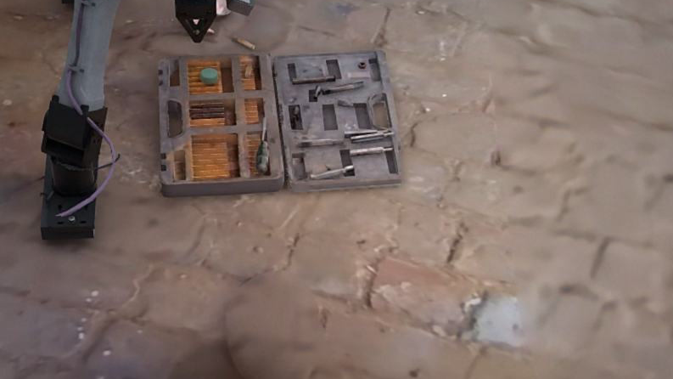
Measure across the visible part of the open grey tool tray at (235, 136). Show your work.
Actual span ≈ 19.5 cm
Opposite edges: (159, 127), (278, 121)
Span in the image = √((278 - 159)² + (127 - 121)²) = 119 px
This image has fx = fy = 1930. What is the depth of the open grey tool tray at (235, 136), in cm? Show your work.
Distance from the camera = focal length × actual span / span in the image = 1930 × 19.5 / 119 = 316.3 cm
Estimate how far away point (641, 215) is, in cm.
311.3
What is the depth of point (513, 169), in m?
3.18
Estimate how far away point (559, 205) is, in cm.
312.4
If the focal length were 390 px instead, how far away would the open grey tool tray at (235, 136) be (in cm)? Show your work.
Distance from the camera = focal length × actual span / span in the image = 390 × 19.5 / 119 = 63.9 cm
